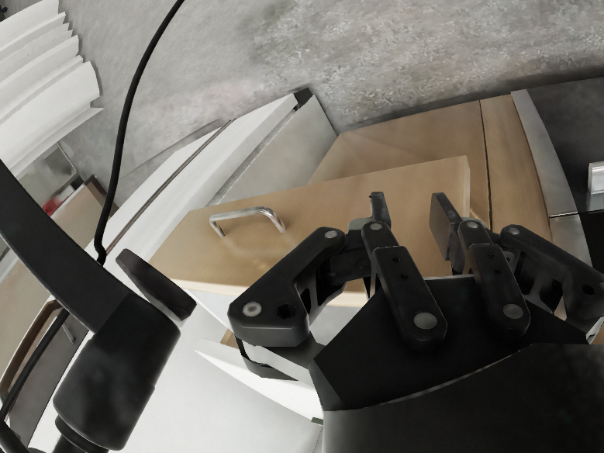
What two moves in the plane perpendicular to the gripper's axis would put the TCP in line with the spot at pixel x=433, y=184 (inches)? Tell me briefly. Go 1.6 in right and 0.8 in down.
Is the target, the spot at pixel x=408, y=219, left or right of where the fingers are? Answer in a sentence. The spot at pixel x=408, y=219 is positioned to the gripper's right.
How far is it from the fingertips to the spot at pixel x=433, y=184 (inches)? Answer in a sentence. The Euclidean distance from the gripper fingertips to the spot at pixel x=433, y=184 is 3.8 in.
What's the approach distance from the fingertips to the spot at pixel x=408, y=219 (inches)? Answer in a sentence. The forward offset of the spot at pixel x=408, y=219 from the gripper's fingertips along the approach axis is 2.2 in.
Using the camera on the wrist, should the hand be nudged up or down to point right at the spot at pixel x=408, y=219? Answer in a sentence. Judging by the wrist camera, the tool tip reaches alignment with the spot at pixel x=408, y=219 by moving down.
